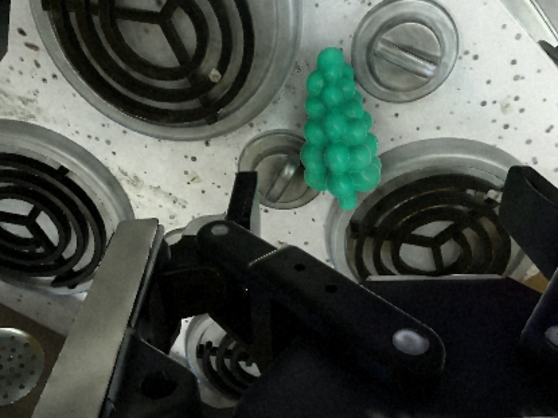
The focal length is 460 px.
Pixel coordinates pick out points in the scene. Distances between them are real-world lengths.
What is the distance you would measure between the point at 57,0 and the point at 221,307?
0.179 m

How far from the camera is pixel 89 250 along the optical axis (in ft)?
1.042

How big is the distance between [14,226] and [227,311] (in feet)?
0.823

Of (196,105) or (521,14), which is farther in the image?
(521,14)

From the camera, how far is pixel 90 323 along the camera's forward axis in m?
0.081

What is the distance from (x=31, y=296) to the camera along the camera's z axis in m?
0.355

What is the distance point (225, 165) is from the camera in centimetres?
27.8

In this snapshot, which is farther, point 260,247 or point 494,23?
point 494,23

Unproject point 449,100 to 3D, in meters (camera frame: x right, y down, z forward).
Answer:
(0.093, -0.059, 0.245)

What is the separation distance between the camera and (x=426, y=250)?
0.295 metres

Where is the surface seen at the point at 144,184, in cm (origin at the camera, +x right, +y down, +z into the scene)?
(-8.5, -1.5, 29.0)

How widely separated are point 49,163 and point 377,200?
20.2cm

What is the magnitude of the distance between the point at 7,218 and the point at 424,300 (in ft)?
0.956

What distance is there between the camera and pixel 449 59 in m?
0.228

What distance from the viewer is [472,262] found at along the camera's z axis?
0.974 feet

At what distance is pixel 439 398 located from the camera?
2.83 inches
